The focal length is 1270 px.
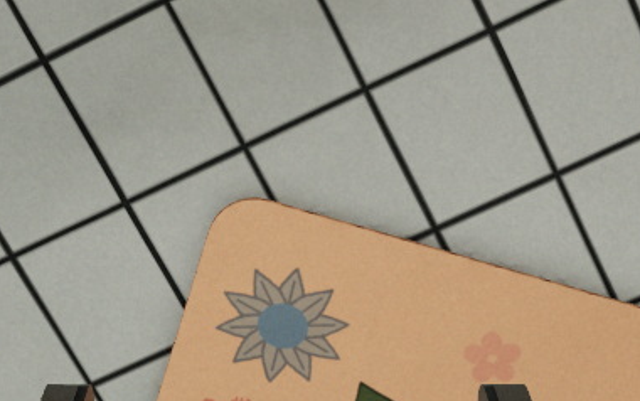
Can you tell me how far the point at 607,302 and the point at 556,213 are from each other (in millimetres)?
32

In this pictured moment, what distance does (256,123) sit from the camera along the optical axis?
1.181ft

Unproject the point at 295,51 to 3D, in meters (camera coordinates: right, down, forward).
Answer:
(-0.007, -0.042, 0.353)

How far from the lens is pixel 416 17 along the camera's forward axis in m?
0.351

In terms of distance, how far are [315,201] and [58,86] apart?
0.081 metres

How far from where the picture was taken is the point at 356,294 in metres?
0.375

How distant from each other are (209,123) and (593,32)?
11.1 cm

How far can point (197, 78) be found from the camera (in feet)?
1.163

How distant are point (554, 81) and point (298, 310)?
0.327ft

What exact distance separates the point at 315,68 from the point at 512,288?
8.8 centimetres

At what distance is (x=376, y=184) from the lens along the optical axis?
1.206 ft

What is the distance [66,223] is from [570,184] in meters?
0.147

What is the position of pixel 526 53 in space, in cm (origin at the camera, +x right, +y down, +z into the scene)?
(5.8, -4.1, 35.5)

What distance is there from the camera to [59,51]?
0.351m

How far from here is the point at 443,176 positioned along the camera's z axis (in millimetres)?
367

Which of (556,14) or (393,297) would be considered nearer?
(556,14)

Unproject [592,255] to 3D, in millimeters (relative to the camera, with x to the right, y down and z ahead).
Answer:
(80, 16, 377)

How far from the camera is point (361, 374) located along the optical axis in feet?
1.262

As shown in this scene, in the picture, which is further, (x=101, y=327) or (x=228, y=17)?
(x=101, y=327)

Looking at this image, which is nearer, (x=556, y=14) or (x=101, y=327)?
(x=556, y=14)

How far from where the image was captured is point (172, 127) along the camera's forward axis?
359 millimetres
